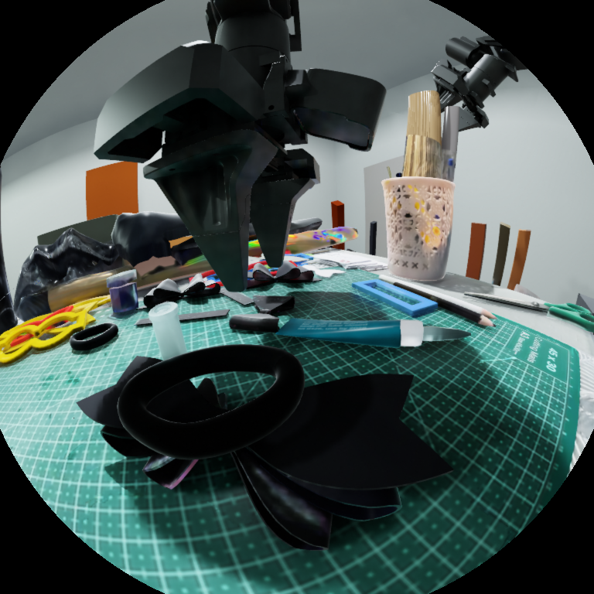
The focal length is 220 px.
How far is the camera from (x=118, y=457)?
4.5 cm

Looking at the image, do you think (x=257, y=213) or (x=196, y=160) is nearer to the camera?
(x=196, y=160)

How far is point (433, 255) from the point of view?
0.22 m

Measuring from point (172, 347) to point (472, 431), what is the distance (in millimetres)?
136

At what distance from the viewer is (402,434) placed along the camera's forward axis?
0.122 feet

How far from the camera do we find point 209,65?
0.03 metres

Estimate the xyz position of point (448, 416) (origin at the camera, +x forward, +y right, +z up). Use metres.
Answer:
(0.062, 0.056, -0.045)

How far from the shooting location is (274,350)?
5.7 centimetres

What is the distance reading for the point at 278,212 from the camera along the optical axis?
0.538 ft

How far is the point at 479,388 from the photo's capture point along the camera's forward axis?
7.0 cm

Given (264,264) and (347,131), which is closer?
(347,131)

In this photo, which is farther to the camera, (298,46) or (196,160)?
(298,46)

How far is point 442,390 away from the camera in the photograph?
75 millimetres

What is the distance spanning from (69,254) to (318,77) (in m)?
0.34

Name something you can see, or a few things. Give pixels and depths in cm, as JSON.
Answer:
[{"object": "black glitter looped bow", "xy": [164, 296], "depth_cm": 18.2}, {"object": "blue rectangle template", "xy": [425, 305], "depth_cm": 15.0}, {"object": "small black glitter bow", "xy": [263, 302], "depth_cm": 16.7}, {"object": "black hair elastic", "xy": [199, 446], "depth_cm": 3.0}, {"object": "large black bow", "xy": [345, 473], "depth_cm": 3.1}, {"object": "pink lace pattern holder", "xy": [409, 231], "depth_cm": 22.7}]

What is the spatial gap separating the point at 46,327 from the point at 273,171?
0.855 ft

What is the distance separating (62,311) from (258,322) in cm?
23.5

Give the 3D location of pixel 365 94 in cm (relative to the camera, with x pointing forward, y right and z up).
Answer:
(7.5, 3.4, 10.1)
